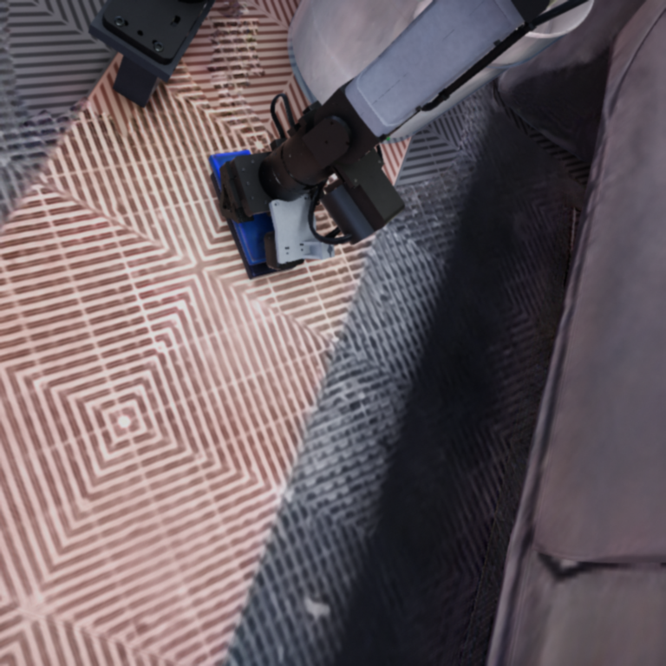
(1) depth from camera for point (x=664, y=401)
Solution: 50.9 cm
(2) Say the depth of point (x=614, y=355).
Solution: 58.0 cm
(3) distance camera point (x=587, y=415)
Solution: 57.6 cm
(4) How far does point (x=360, y=133) lie from the point of view of this shot?
Solution: 58.7 cm
(5) From point (x=584, y=336), how far is point (x=614, y=355)?
Solution: 5.8 cm
(6) Note to self: check how much farther point (x=282, y=219) is from the camera than point (x=562, y=505).
Solution: 17.8 cm
(7) Estimate the real-world distance between point (x=664, y=401) and point (x=562, y=505).
Solution: 11.9 cm
(8) Point (x=584, y=336) is less than 98 cm from camera, true?
Solution: yes
